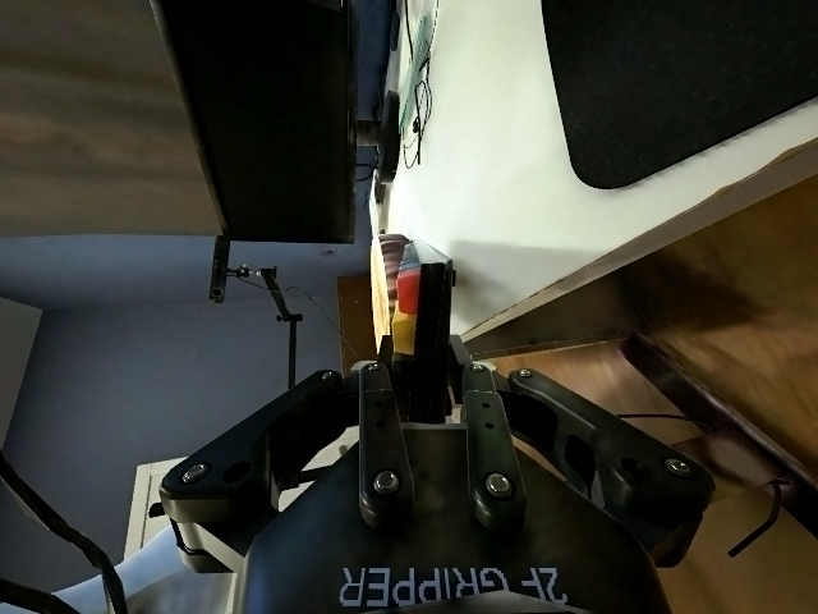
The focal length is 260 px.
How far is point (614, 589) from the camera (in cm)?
4.6
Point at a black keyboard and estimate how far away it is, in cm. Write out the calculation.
Pixel: (419, 333)
Edges: (392, 330), (449, 332)
Size in the image = sqrt((449 - 392)^2 + (332 - 330)^2) = 57 px
Actual size ≈ 2.7 cm
Distance from the camera = focal length * actual size / size in the image = 260 * 2.7 / 57 = 12.3 cm
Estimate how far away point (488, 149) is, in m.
0.281
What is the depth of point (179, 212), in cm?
99.4
